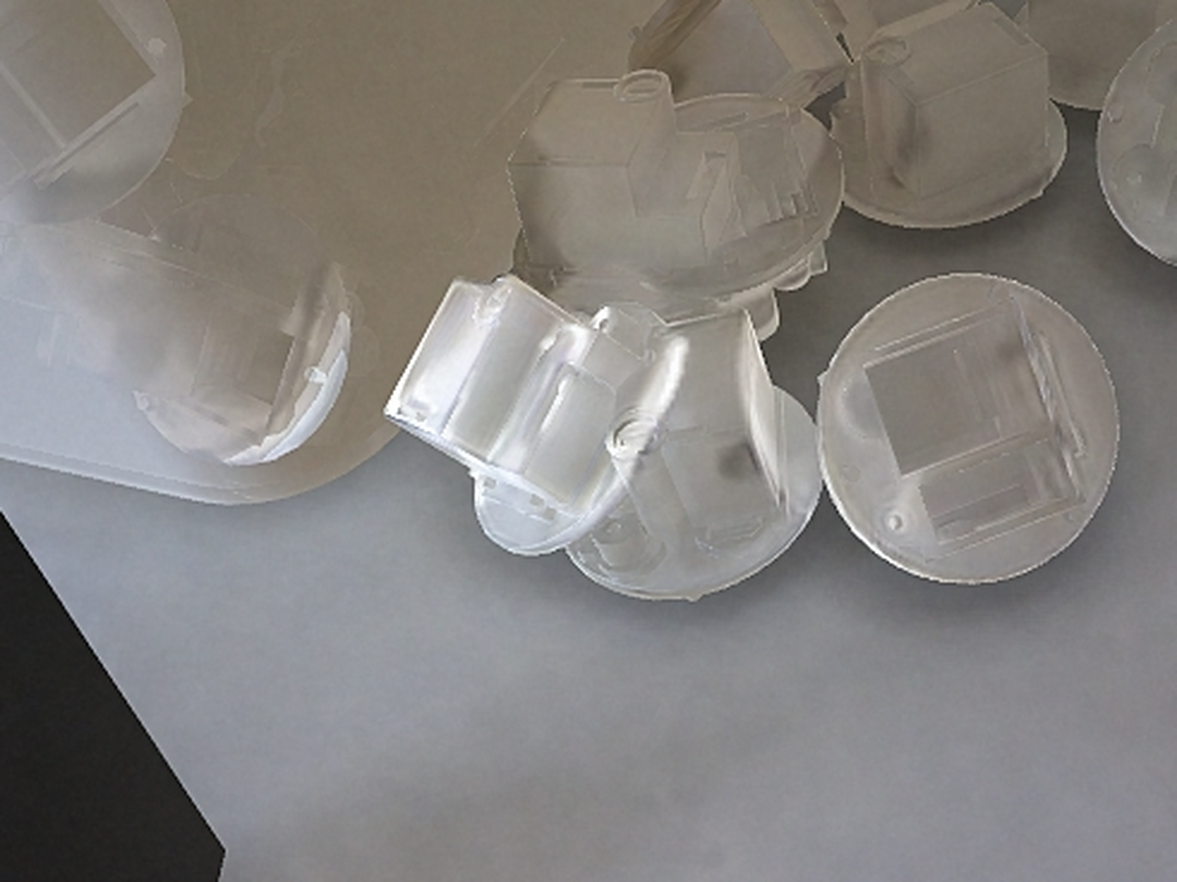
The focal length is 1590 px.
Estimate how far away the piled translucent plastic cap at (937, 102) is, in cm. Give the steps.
Physical span ≈ 2.4 cm
Endpoints: (919, 29), (969, 225)
Span in pixels = sqrt((969 - 919)^2 + (225 - 29)^2) = 202 px
Distance from the camera = focal length * physical span / span in pixels = 1590 * 2.4 / 202 = 18.9 cm
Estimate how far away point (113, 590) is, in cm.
18.3
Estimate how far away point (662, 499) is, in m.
0.157
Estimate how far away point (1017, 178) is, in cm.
19.0
